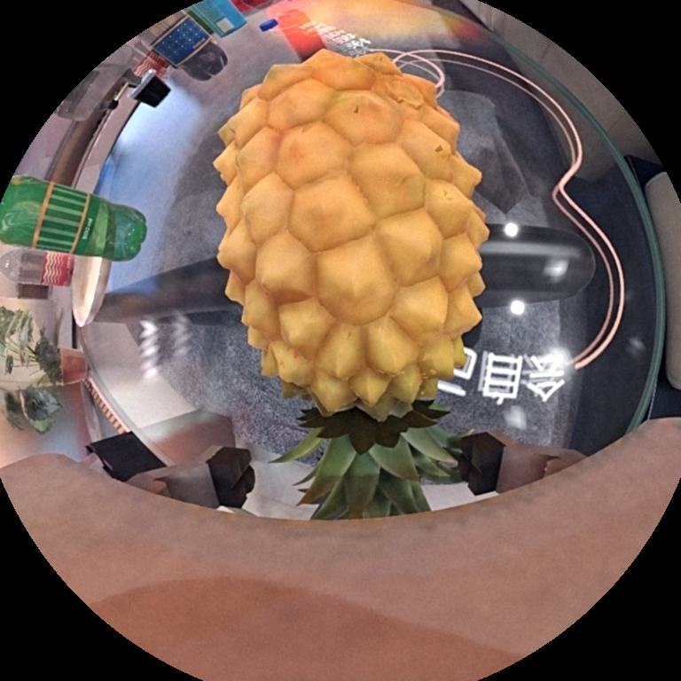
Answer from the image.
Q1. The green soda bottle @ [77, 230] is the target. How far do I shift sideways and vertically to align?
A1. Left 9.5 inches and up 5.6 inches

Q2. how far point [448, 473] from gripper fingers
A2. 1.9 inches

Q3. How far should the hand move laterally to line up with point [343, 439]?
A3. Left 0.2 inches

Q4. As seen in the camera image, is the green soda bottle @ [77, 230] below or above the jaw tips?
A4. Above

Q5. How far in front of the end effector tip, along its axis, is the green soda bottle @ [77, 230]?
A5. 1.4 inches

